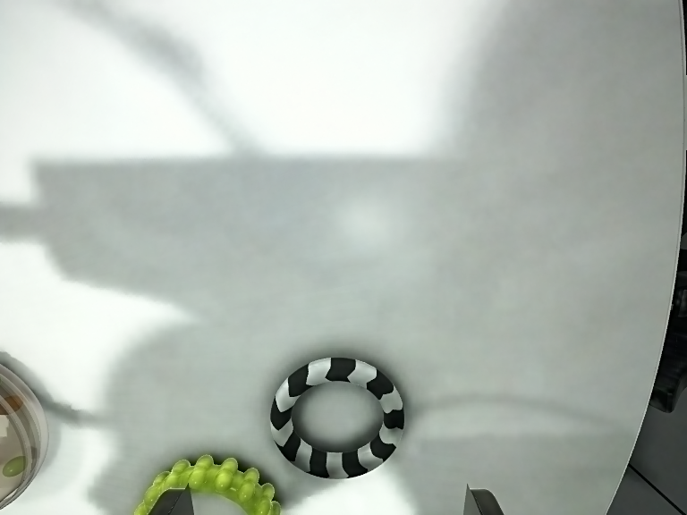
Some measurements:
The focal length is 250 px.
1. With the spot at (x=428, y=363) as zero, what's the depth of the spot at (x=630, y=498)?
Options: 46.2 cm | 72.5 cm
72.5 cm
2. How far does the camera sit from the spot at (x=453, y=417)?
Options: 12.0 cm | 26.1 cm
12.0 cm
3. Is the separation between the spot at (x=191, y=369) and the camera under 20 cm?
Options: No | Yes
Yes
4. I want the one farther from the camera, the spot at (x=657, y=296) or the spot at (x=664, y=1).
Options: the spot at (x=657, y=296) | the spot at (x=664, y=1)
the spot at (x=657, y=296)
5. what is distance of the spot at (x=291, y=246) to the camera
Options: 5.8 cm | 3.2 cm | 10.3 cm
10.3 cm
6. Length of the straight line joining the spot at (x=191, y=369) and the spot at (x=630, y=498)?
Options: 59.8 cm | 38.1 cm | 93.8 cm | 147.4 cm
147.4 cm
